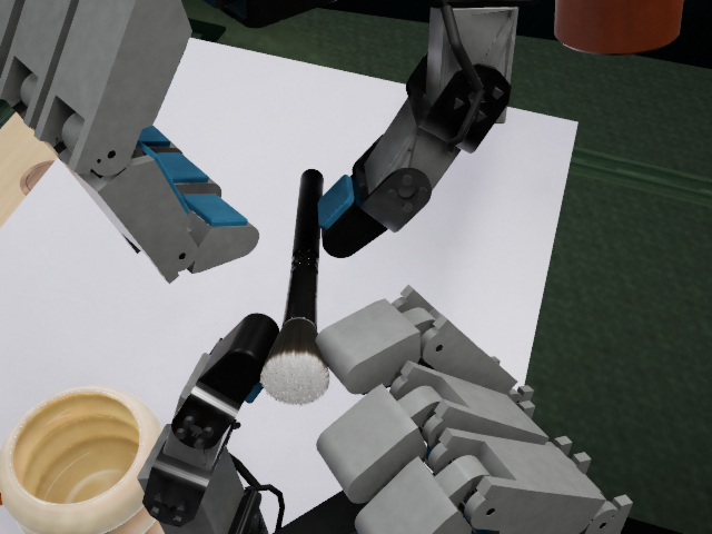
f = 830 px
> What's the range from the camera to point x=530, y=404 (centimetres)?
Approx. 32 centimeters
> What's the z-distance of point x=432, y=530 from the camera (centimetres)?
Approx. 24 centimeters
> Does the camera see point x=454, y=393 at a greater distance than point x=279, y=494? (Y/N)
N
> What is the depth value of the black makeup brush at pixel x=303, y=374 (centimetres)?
Approx. 29 centimeters
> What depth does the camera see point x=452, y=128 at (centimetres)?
Approx. 29 centimeters
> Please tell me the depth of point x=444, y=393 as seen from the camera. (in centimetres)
Approx. 29 centimeters
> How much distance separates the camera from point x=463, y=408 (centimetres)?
Approx. 27 centimeters
